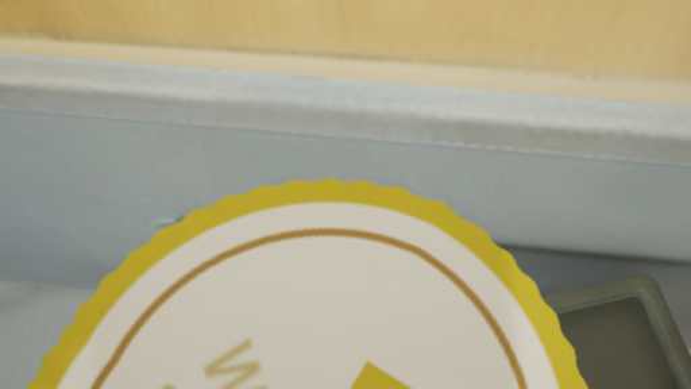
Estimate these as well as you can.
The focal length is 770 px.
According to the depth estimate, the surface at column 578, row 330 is 23.8 cm from the camera.
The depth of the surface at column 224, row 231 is 11.2 cm.
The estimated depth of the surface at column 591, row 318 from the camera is 24.0 cm.
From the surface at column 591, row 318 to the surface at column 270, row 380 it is 16.2 cm.
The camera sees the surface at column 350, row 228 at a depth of 11.2 cm.
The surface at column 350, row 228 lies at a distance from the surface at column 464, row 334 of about 2.2 cm.
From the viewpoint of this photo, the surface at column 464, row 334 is 10.6 cm away.
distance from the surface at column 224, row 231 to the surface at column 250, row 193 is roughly 0.7 cm
